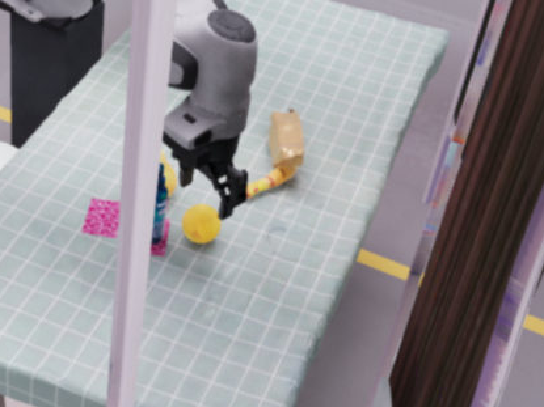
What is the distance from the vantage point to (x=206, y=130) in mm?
1537

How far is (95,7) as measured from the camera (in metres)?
2.236

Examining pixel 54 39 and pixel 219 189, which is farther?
pixel 54 39

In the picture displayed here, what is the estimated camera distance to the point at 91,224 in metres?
1.752

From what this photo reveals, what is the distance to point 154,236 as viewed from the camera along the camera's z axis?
5.656 feet

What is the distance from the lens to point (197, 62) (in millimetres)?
1498

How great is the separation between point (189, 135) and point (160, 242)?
10.81 inches

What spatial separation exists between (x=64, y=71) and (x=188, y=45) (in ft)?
2.609

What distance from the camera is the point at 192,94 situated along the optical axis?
5.103ft

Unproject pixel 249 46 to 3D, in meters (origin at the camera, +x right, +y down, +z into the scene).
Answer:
(-0.031, -0.217, 1.483)

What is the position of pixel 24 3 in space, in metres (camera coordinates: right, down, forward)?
(-0.507, -0.409, 2.174)

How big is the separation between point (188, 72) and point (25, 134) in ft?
3.241

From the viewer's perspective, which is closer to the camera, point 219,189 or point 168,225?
point 219,189

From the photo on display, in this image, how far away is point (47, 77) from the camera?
2.257 metres

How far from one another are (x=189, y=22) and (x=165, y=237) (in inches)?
15.95

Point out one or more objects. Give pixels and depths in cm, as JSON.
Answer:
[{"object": "yellow ball", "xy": [198, 230], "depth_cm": 171.8}]

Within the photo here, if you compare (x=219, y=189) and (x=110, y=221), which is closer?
(x=219, y=189)

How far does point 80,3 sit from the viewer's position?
2174 millimetres
